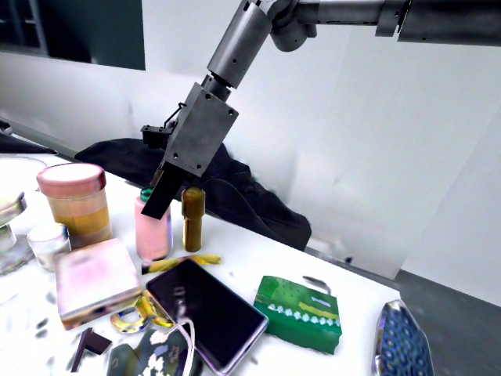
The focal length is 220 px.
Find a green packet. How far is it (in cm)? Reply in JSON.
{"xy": [292, 311], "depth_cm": 26.8}
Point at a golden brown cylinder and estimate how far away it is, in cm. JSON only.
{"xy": [192, 233], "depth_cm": 35.5}
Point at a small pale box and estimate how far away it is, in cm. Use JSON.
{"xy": [85, 276], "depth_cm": 26.8}
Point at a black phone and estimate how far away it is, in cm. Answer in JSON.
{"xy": [221, 335], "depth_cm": 23.6}
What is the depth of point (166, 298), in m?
0.272
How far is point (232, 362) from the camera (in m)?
0.214
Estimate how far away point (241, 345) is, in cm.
22.9
